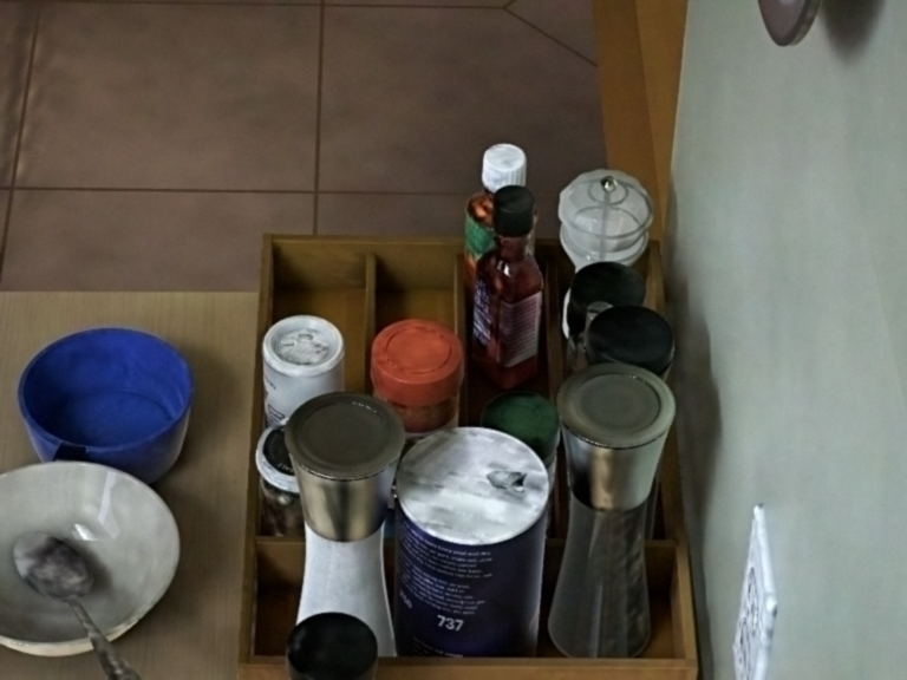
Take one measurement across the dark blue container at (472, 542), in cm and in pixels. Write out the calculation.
True size ~ 8.4 cm
Edges: (395, 541), (544, 543)
Apparent size = sqrt((544 - 395)**2 + (543 - 541)**2) = 149 px
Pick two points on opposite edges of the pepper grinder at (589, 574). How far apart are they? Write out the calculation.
True size ~ 5.1 cm
Edges: (558, 574), (646, 574)
Apparent size = 646 - 558 = 88 px
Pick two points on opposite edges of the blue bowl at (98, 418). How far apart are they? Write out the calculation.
True size ~ 11.0 cm
Edges: (20, 381), (188, 417)
Apparent size = sqrt((188 - 20)**2 + (417 - 381)**2) = 172 px
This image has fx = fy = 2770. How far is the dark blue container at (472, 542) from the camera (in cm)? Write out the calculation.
Depth = focal length * true size / apparent size = 2770 * 8.4 / 149 = 156.2 cm
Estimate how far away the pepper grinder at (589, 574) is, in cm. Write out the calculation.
Depth = focal length * true size / apparent size = 2770 * 5.1 / 88 = 160.5 cm
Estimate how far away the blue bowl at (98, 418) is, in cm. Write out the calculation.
Depth = focal length * true size / apparent size = 2770 * 11.0 / 172 = 177.2 cm
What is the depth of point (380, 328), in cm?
183.0
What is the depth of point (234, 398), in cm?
179.5
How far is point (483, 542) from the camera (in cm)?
151.8
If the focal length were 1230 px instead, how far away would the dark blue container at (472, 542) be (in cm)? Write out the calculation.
Depth = focal length * true size / apparent size = 1230 * 8.4 / 149 = 69.3 cm
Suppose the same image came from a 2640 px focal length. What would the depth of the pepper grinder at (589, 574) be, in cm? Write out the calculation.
Depth = focal length * true size / apparent size = 2640 * 5.1 / 88 = 153.0 cm
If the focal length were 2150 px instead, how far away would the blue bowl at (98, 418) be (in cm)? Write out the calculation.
Depth = focal length * true size / apparent size = 2150 * 11.0 / 172 = 137.5 cm
